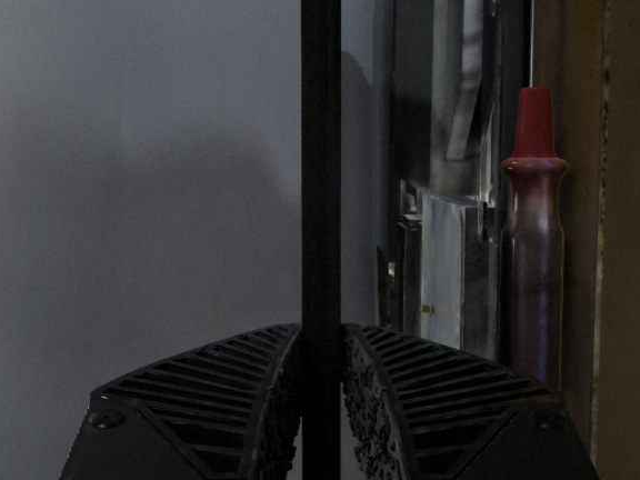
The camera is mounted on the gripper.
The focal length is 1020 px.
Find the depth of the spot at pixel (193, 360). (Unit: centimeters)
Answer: 16.4 cm
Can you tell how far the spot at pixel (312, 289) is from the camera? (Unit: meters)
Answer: 0.180 m
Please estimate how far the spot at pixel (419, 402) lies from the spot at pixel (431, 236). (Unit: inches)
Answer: 7.5 in
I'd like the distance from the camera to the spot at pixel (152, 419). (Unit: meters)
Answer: 0.141 m
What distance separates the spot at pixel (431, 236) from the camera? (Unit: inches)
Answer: 13.2 in
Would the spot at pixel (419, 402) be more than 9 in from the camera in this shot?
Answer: no
